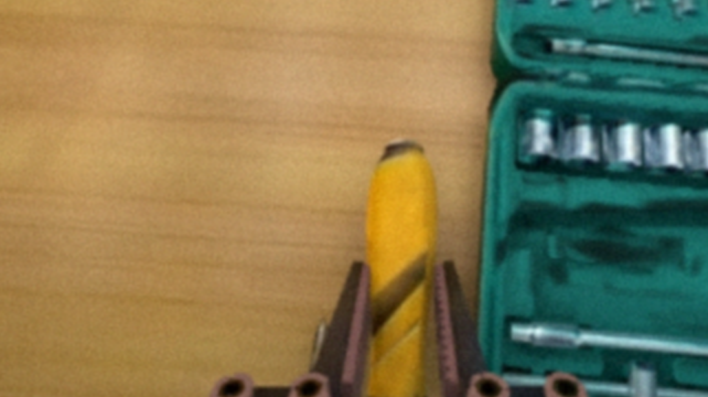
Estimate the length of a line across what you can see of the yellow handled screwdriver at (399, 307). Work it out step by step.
Actual size: about 2.2 cm
Endpoints: (370, 307), (430, 307)
Apparent size = 430 - 370 = 60 px
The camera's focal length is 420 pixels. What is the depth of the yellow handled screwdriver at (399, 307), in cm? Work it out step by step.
Depth = focal length * actual size / apparent size = 420 * 2.2 / 60 = 15.4 cm
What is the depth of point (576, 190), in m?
0.20
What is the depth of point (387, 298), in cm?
15.2
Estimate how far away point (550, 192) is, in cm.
19.9
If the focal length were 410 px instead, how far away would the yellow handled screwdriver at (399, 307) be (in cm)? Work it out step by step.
Depth = focal length * actual size / apparent size = 410 * 2.2 / 60 = 15.0 cm
